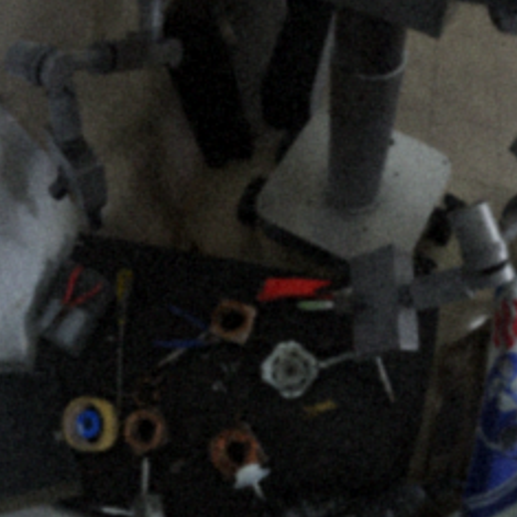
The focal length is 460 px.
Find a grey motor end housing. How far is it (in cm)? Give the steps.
Position in the image: (295, 348)
Edge pixels: (274, 386), (305, 350)
Size in the image = √((305 − 274)² + (386 − 350)²) = 48 px
Real size ≈ 8.4 cm
Distance from the camera = focal length × real size ÷ size in the image = 460 × 8.4 ÷ 48 = 80.5 cm
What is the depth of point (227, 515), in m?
0.74
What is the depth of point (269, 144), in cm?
173.8
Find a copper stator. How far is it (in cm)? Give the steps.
Position in the image: (216, 445)
Edge pixels: (213, 463), (257, 440)
Size in the image = √((257 − 213)² + (463 − 440)²) = 50 px
Real size ≈ 8.2 cm
Distance from the camera = focal length × real size ÷ size in the image = 460 × 8.2 ÷ 50 = 75.4 cm
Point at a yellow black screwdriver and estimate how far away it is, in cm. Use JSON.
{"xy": [126, 293], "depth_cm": 83.3}
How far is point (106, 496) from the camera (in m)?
0.76
